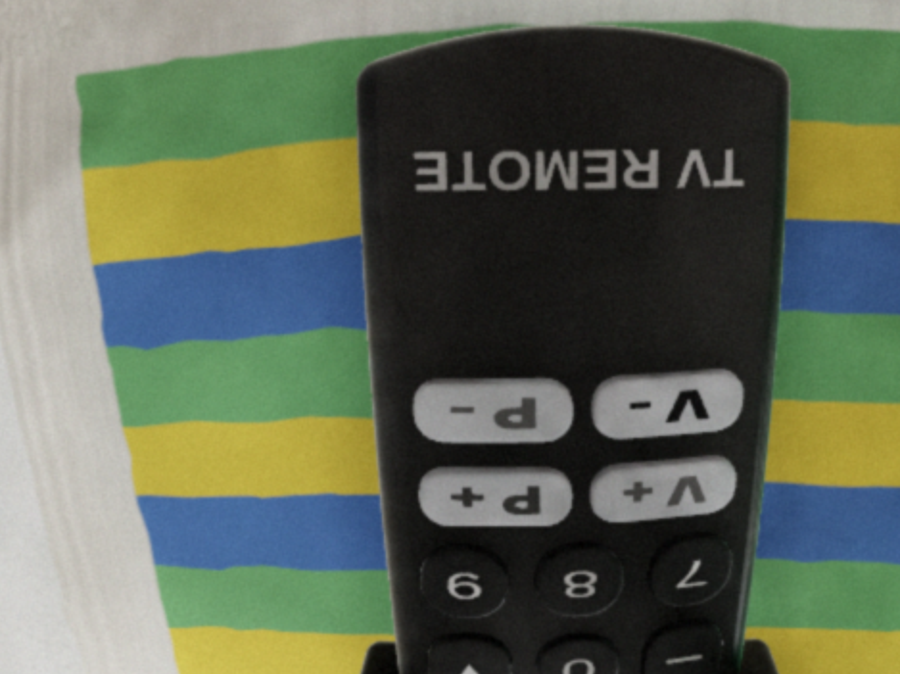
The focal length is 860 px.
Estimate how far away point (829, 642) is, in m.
0.123
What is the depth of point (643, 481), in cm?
7.6
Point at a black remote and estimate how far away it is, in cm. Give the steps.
Pixel: (636, 457)
Edge pixels: (381, 508), (761, 508)
Size in the image = 761 - 381 = 380 px
Real size ≈ 3.6 cm
Distance from the camera = focal length · real size / size in the image = 860 · 3.6 / 380 = 8.1 cm
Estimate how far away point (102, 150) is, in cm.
10.1
